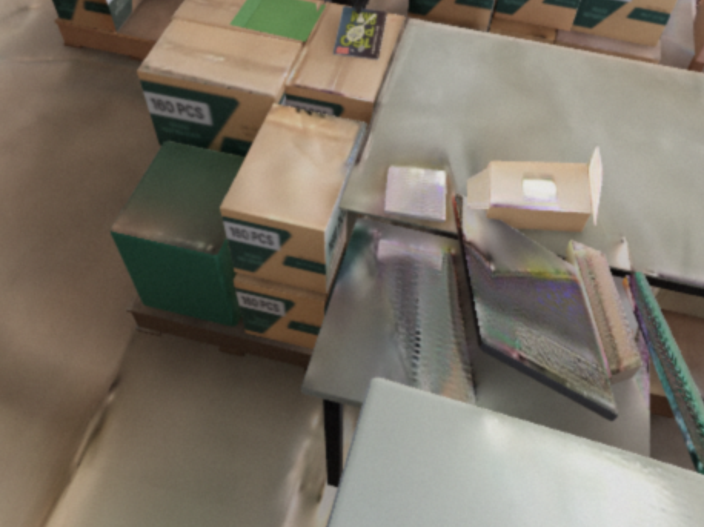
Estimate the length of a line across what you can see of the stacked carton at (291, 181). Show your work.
Actual span ≈ 50.6 cm
Endpoints: (271, 281), (306, 110)
Apparent span = √((306 − 271)² + (281 − 110)²) = 175 px
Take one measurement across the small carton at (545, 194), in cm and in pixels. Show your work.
Actual span ≈ 34.8 cm
Endpoints: (471, 208), (600, 184)
Apparent span = √((600 − 471)² + (208 − 184)²) = 131 px
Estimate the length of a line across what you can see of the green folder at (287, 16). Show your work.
Actual span ≈ 25.7 cm
Endpoints: (241, 6), (314, 23)
Apparent span = √((314 − 241)² + (23 − 6)²) = 75 px
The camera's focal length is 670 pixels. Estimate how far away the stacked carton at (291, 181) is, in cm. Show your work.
Depth = focal length × actual span / apparent span = 670 × 50.6 / 175 = 193.7 cm
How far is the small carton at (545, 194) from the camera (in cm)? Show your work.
Depth = focal length × actual span / apparent span = 670 × 34.8 / 131 = 178.0 cm
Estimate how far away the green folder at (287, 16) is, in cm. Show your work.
Depth = focal length × actual span / apparent span = 670 × 25.7 / 75 = 229.6 cm
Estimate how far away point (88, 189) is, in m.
2.715
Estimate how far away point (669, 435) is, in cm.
222.3
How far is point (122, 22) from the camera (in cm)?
310.5
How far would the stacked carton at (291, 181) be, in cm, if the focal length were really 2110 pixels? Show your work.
Depth = focal length × actual span / apparent span = 2110 × 50.6 / 175 = 610.1 cm
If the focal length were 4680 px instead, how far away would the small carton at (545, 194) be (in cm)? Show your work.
Depth = focal length × actual span / apparent span = 4680 × 34.8 / 131 = 1243.2 cm
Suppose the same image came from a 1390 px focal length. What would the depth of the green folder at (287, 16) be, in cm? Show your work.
Depth = focal length × actual span / apparent span = 1390 × 25.7 / 75 = 476.3 cm
